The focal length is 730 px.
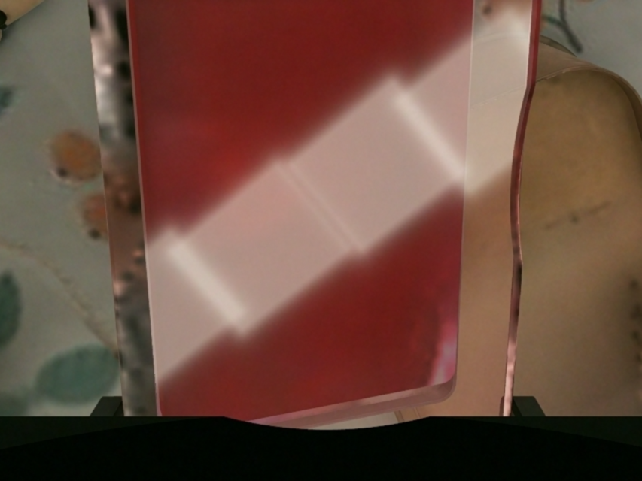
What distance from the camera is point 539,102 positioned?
22.6 centimetres

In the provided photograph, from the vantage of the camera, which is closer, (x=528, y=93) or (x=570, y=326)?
(x=528, y=93)

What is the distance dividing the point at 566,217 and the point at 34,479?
236 mm

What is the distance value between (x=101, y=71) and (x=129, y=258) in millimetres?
37

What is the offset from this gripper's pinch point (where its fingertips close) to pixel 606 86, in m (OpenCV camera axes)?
(0.090, -0.092, 0.052)

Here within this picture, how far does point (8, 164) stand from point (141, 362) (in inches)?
5.95

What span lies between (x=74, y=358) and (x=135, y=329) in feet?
0.515

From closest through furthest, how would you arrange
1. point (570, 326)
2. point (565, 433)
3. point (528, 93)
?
point (565, 433) < point (528, 93) < point (570, 326)

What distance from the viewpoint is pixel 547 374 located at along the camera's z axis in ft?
0.827

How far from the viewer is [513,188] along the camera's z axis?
143 millimetres

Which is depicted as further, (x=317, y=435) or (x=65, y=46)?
(x=65, y=46)

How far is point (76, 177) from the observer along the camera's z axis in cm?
27.4

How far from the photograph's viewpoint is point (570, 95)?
226mm

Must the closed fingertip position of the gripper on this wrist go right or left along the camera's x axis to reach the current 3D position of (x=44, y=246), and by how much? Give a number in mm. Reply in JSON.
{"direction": "left", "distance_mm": 106}

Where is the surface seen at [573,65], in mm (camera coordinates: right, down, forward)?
(75, -52, 216)

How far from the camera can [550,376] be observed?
0.828 ft

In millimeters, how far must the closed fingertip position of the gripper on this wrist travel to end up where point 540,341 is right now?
106

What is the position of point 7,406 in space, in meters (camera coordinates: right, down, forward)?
(-0.128, 0.068, 0.297)

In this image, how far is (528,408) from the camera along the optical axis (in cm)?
15.7

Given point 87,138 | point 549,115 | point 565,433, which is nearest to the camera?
point 565,433

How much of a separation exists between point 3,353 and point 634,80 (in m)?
0.269

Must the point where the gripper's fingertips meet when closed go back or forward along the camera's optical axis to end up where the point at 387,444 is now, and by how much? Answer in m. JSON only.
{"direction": "back", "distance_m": 0.157}

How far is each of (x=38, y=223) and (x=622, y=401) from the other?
8.87 inches

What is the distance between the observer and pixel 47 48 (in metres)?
0.261

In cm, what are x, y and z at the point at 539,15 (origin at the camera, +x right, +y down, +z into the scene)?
(4.0, -4.2, 13.4)

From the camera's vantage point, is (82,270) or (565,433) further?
(82,270)

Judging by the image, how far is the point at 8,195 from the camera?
0.900 feet
